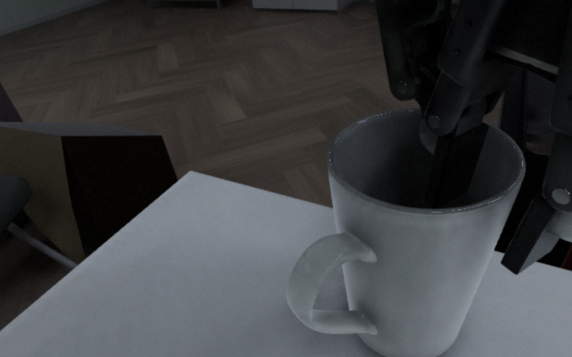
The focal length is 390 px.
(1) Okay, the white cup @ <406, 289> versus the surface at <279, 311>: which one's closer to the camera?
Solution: The white cup @ <406, 289>
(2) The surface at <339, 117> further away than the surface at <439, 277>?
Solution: Yes
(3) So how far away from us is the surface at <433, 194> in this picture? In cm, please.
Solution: 16.3 centimeters
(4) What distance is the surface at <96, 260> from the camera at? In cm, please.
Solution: 33.0 centimeters
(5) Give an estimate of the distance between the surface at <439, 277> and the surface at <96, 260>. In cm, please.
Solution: 28.0 centimeters
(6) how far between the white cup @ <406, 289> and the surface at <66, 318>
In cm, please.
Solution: 24.8 centimeters
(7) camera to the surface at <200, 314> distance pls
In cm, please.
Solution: 27.3 centimeters
